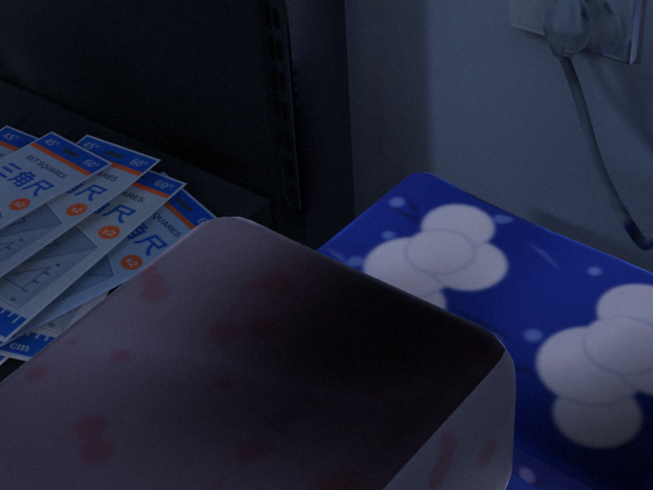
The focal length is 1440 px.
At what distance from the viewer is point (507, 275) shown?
72.2 cm

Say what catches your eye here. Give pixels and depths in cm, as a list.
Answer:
- power cable (570, 24): 84.8 cm
- set square packet (94, 192): 102.1 cm

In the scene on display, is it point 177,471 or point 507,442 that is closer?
point 177,471

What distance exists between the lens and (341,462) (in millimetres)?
510

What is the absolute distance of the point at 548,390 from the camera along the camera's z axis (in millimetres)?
662

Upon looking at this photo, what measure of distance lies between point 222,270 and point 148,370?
0.061 m

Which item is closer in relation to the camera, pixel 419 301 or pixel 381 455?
pixel 381 455

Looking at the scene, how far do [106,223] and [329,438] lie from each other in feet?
1.698

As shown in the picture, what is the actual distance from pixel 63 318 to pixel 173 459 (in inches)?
17.63

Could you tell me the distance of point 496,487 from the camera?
0.584 meters

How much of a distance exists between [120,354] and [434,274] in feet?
0.711

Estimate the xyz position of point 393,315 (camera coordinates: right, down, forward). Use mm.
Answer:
(26, 28, 567)

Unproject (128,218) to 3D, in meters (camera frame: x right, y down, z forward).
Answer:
(-0.138, -0.018, 1.008)

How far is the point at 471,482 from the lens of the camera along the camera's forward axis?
55.8cm

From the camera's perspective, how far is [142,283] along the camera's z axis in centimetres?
58.8

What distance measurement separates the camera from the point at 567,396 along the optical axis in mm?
659

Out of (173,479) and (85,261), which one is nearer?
(173,479)

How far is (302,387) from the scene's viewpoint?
0.539 m
